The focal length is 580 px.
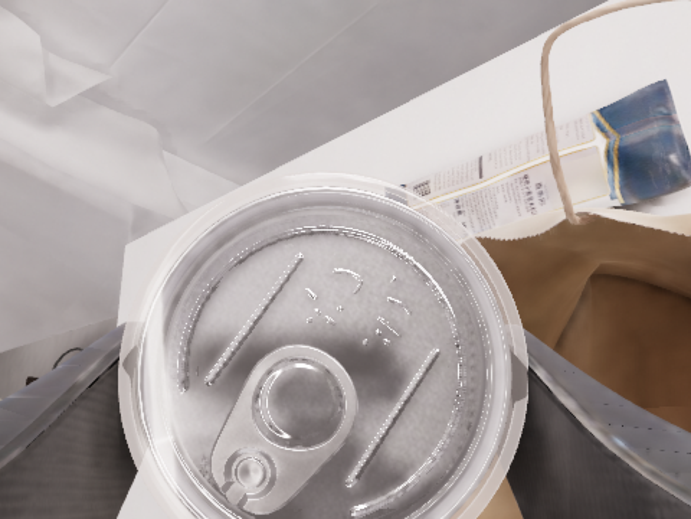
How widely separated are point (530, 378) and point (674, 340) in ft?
1.33

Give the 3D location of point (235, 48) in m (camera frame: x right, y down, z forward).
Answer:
(-0.200, -0.383, 1.052)

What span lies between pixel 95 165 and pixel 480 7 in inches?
30.30

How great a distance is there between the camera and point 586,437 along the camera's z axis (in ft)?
0.27

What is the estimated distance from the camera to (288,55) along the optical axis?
107.5 centimetres

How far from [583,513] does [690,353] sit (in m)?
0.42

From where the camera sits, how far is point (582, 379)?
9.9cm

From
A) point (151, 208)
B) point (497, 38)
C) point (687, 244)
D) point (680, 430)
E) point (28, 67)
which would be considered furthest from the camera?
point (151, 208)

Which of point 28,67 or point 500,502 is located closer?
point 500,502

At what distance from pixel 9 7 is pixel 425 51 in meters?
0.70

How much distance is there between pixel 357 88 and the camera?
3.820ft

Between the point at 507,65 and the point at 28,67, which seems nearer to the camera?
the point at 507,65

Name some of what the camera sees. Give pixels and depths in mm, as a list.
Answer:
- can (314, 413): 100 mm

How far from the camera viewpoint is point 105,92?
1.11 metres

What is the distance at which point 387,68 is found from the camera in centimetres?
110.9

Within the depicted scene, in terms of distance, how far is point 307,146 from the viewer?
132.9 cm

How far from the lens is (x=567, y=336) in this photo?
0.49 metres

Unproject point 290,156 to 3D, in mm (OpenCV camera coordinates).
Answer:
(-130, -242, 1361)
